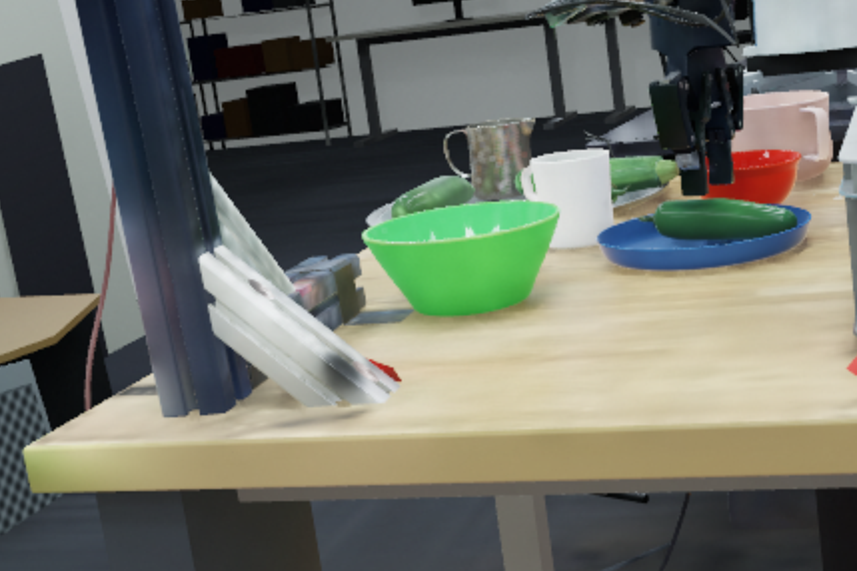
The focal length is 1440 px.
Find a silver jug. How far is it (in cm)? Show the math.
Position in the image: (508, 136)
Endpoints: (489, 122), (489, 199)
Apparent size = 199 - 122 = 77 px
Real size ~ 8.7 cm
Distance = focal length * real size / apparent size = 1440 * 8.7 / 77 = 162.7 cm
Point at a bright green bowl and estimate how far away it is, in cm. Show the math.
Position in the image: (468, 282)
Endpoints: (383, 270), (546, 249)
Apparent size = sqrt((546 - 383)**2 + (270 - 249)**2) = 164 px
Real size ~ 12.6 cm
Distance = focal length * real size / apparent size = 1440 * 12.6 / 164 = 110.6 cm
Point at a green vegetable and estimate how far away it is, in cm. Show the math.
Position in the image: (712, 226)
Endpoints: (639, 219), (796, 219)
Apparent size = 796 - 639 = 157 px
Real size ~ 13.8 cm
Distance = focal length * real size / apparent size = 1440 * 13.8 / 157 = 126.6 cm
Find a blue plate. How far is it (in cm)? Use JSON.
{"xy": [644, 246], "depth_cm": 127.1}
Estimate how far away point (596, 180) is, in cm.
129.6
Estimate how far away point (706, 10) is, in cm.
118.2
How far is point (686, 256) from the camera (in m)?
1.147
